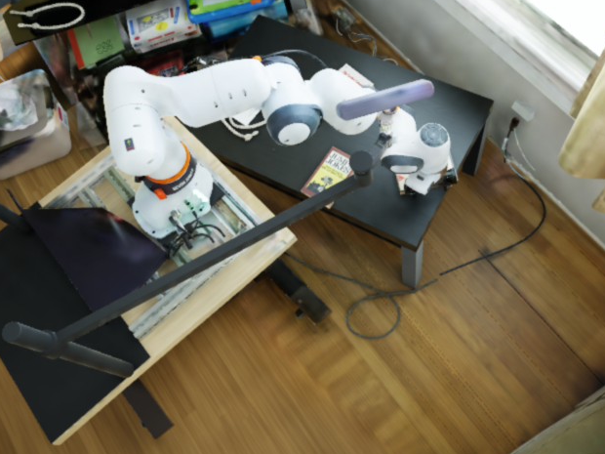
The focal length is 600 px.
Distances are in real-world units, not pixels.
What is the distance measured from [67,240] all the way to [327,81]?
0.80 meters

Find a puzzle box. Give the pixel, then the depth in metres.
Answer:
(122, 56), 2.355 metres

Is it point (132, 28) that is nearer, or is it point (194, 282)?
point (194, 282)

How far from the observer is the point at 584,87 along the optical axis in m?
1.42

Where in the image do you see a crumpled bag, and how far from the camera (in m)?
[9, 107], 2.539 m

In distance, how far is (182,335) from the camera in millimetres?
1483

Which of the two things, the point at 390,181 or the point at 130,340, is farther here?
the point at 390,181

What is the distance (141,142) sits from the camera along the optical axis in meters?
1.20

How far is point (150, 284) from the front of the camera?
1134mm

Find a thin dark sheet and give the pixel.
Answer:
(79, 238)

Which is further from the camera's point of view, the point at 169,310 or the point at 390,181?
the point at 390,181

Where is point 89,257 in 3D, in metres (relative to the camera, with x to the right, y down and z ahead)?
(-0.545, 0.077, 1.534)

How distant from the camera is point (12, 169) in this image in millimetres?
2599

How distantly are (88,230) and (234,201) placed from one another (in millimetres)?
389

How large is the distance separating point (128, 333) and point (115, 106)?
581mm

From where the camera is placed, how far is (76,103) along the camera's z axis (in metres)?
2.73

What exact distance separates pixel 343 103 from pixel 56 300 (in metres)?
0.98

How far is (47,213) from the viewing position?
5.278 ft

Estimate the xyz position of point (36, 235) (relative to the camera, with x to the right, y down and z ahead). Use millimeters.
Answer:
(-734, 24, 1658)

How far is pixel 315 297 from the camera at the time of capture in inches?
84.10
